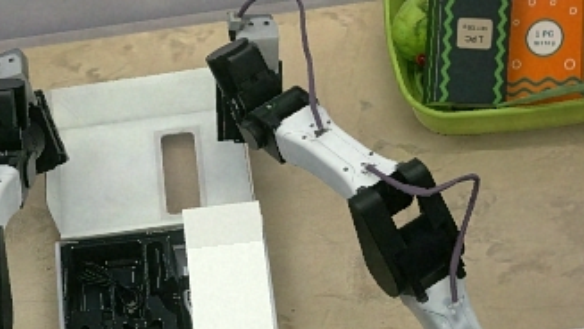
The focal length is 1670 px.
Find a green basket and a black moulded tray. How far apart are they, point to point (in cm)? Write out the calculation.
Green basket: at (458, 126), depth ≈ 221.1 cm
Black moulded tray: at (124, 263), depth ≈ 220.8 cm
Offset in the image plane ≈ 48.0 cm
Depth offset = 221.1 − 220.8 = 0.3 cm
Distance = √(offset in the image plane² + depth offset²) = √(48.0² + 0.3²) = 48.0 cm
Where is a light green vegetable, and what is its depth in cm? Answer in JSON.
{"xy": [408, 27], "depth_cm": 221.4}
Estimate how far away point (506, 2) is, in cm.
216.7
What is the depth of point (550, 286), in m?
2.123
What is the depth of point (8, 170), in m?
1.940
